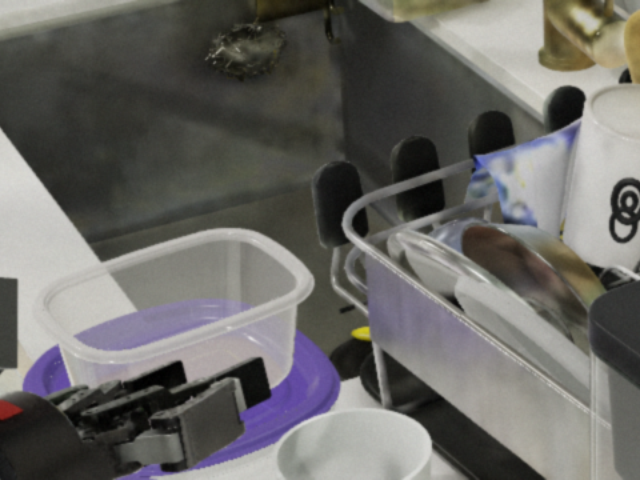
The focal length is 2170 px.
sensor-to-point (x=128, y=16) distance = 2.02 m
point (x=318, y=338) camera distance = 1.91 m
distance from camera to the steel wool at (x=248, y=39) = 2.04 m
